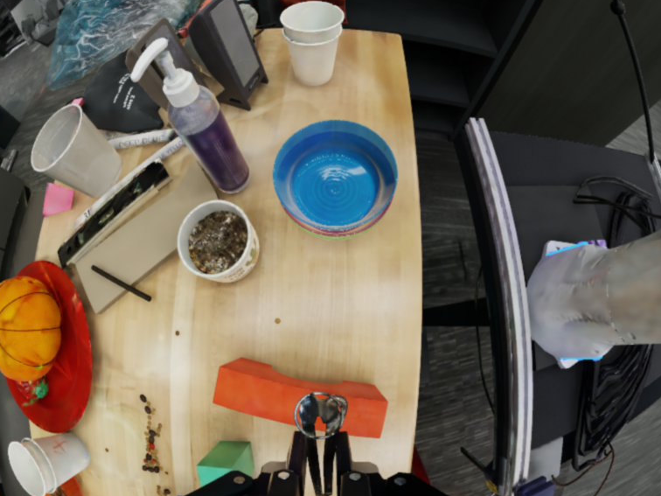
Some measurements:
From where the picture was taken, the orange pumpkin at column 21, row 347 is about 20.8 cm away.
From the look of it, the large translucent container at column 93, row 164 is 29.8 cm from the camera.
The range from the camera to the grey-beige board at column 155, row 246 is 32.8 cm.
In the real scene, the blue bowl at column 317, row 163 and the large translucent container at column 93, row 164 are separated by 29.3 cm, point to point.
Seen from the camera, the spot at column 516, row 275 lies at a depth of 34.7 cm.
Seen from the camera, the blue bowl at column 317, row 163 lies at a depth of 32.8 cm.
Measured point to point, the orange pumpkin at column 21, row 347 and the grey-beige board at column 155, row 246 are 22.3 cm apart.
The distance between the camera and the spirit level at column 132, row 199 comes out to 33.8 cm.
